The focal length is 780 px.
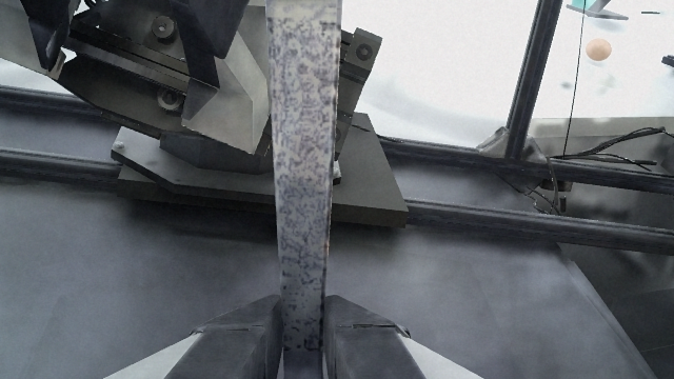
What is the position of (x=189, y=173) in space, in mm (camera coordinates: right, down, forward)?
(-124, -14, 651)

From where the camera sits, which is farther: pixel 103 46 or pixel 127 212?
pixel 127 212

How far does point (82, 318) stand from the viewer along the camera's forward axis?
1.658ft

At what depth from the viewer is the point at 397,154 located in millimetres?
878

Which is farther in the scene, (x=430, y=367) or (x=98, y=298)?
(x=98, y=298)

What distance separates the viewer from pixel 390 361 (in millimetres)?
120

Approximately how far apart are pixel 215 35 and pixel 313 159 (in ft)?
0.213

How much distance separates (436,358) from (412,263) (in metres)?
0.535

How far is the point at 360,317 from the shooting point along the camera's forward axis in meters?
0.145

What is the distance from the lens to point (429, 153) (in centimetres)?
88.1

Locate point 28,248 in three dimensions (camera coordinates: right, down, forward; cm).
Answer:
(-22.7, 4.4, 57.3)

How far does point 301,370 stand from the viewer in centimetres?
16.3

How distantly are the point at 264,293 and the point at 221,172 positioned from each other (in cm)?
13.8

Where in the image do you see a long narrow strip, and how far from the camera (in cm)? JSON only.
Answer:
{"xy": [301, 268], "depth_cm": 15.3}

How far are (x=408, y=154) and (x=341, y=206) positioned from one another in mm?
237

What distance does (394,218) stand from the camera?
0.676 metres

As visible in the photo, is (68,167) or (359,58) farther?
(68,167)

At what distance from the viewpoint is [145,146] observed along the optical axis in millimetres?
689
